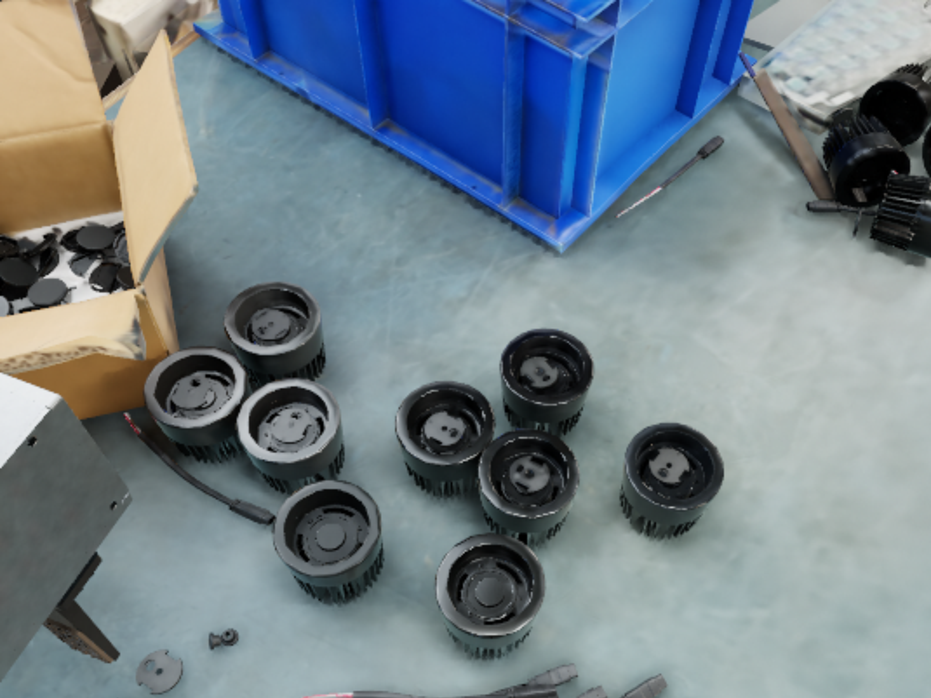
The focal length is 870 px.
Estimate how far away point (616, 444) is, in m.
0.586
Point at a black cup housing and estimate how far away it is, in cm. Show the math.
Position in the image: (282, 394)
Edge pixels: (245, 451), (340, 416)
Span in pixels = √((340 − 245)² + (451 − 416)²) = 101 px
Real span ≈ 5.7 cm
Distance = focal length × real span / span in pixels = 870 × 5.7 / 101 = 49.1 cm
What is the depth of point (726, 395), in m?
0.614
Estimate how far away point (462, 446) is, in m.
0.534
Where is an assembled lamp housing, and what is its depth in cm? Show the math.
Position in the image: (917, 227)
Edge pixels: (902, 248), (926, 177)
Span in pixels = √((926 − 902)² + (248 − 177)²) = 75 px
Real span ≈ 5.5 cm
Distance = focal length × real span / span in pixels = 870 × 5.5 / 75 = 63.8 cm
